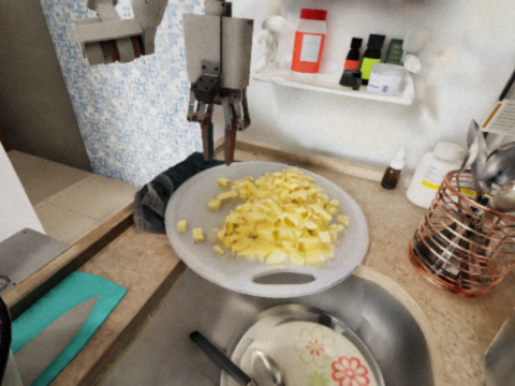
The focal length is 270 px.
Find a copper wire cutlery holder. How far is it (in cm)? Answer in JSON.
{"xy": [450, 269], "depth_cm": 36.9}
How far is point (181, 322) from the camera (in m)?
0.394
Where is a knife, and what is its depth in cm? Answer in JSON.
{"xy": [52, 341], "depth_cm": 25.9}
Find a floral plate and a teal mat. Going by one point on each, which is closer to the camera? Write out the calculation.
Floral plate: pixel (317, 340), depth ≈ 40.1 cm
Teal mat: pixel (81, 286), depth ≈ 31.3 cm
Comparison: 31.3 < 40.1
Closer to the camera: teal mat
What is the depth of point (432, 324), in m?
0.309
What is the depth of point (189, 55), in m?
0.357
